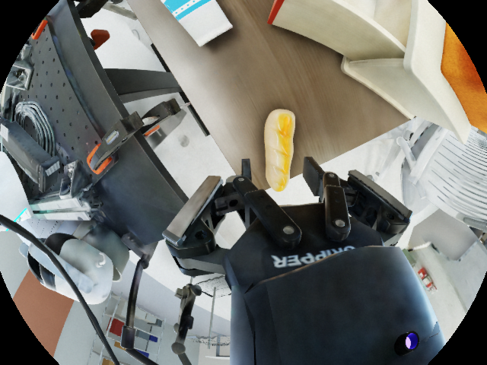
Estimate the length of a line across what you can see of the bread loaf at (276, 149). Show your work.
Actual size ≈ 3.2 cm
Opposite edges: (265, 149), (293, 151)
Size in the image = √((293 - 265)² + (151 - 149)²) = 28 px
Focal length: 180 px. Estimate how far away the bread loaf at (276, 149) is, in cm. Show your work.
Depth = focal length × actual size / size in the image = 180 × 3.2 / 28 = 20.6 cm
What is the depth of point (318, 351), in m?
0.022
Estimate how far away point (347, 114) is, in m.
0.186
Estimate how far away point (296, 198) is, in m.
1.124
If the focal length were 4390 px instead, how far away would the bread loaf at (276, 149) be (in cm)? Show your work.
Depth = focal length × actual size / size in the image = 4390 × 3.2 / 28 = 501.7 cm
